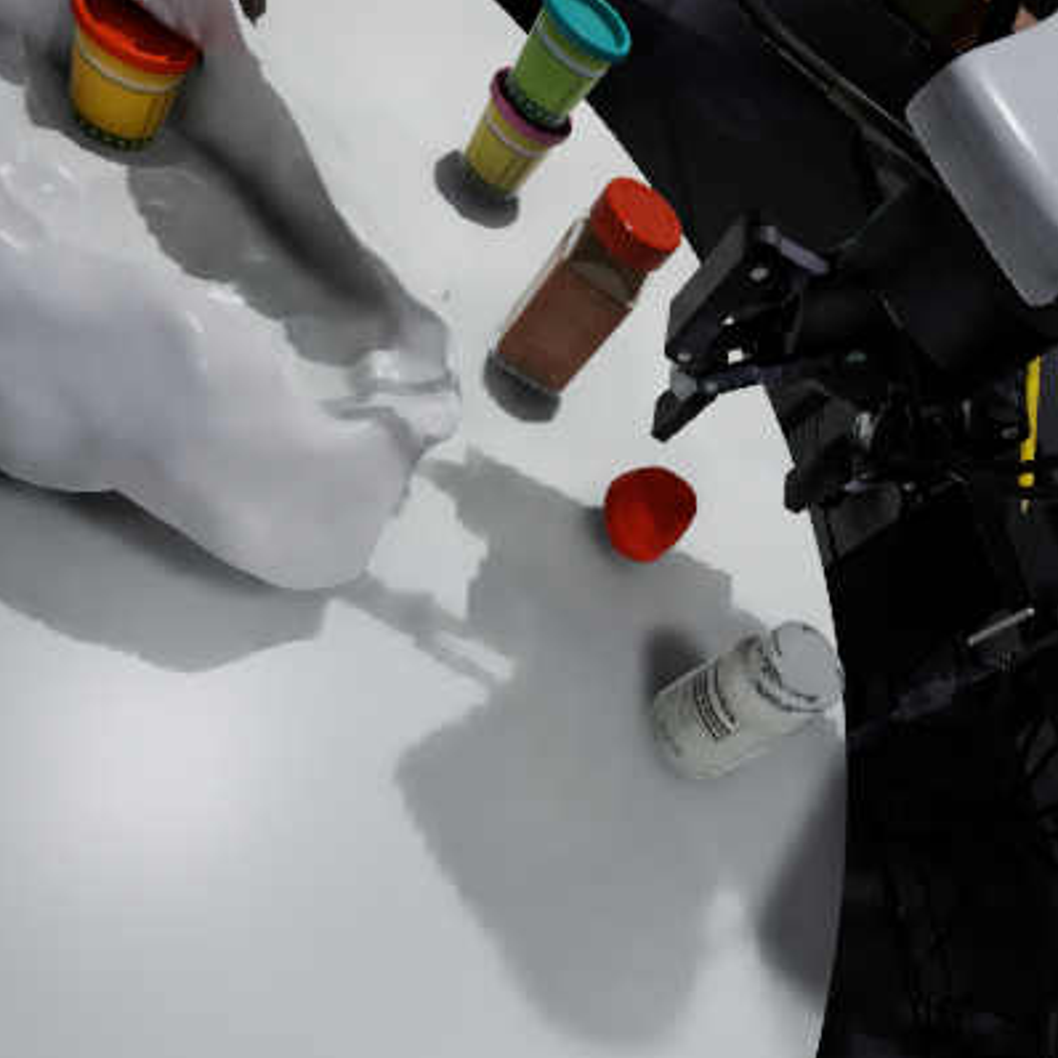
the red ball seen at (668, 506) breadth ... 47 mm.
distance camera to the red ball seen at (668, 506) ... 478 mm.
grip width for the jar seen at (578, 267) ... 51 mm.
